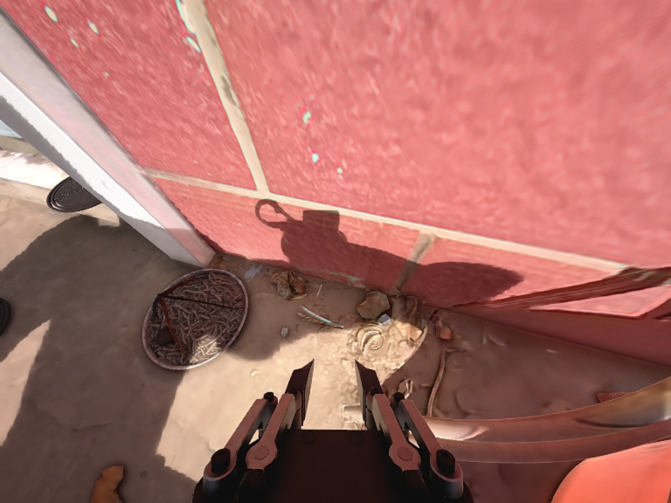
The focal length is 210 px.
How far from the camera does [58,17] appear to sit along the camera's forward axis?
146 millimetres

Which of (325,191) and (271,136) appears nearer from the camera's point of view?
(271,136)

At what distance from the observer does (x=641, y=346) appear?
11.39 inches

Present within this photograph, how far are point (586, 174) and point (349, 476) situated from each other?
214 millimetres

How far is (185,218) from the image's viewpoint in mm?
336

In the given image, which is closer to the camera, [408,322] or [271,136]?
[271,136]

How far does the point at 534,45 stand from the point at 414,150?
70mm

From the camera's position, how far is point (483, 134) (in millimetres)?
135

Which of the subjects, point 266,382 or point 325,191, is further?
point 266,382

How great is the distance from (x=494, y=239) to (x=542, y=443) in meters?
0.185

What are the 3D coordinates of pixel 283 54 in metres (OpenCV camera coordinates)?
(-0.032, -0.121, 0.130)

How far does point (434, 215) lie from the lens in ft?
0.656

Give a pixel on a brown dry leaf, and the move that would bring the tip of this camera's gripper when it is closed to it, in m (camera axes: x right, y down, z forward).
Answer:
(109, 480), offset (-0.267, 0.175, 0.066)

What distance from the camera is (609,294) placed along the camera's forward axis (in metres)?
0.223

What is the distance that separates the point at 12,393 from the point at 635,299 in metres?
0.786

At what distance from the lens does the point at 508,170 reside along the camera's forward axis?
5.88 inches

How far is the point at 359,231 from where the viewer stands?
0.251 metres

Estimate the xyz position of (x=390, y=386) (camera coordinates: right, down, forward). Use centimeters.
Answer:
(7.8, 19.4, 30.4)
